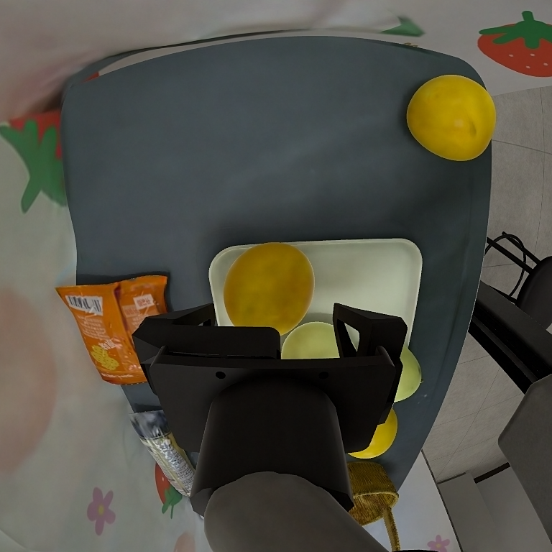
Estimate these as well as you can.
<question>you're the gripper. is pixel (126, 294) less than 13 inches from your fingertips?</question>
<answer>yes</answer>
<question>In 3D, how far are the fingertips from pixel (290, 284)? Measure in inches.</question>
<answer>about 0.9 inches</answer>
<question>So how far away from us is pixel (376, 474) in this picture? Measure in inches.</question>
<answer>about 15.7 inches</answer>
<question>In which lateral direction, left or right, does pixel (376, 474) sit relative to the gripper?</question>
<answer>right</answer>
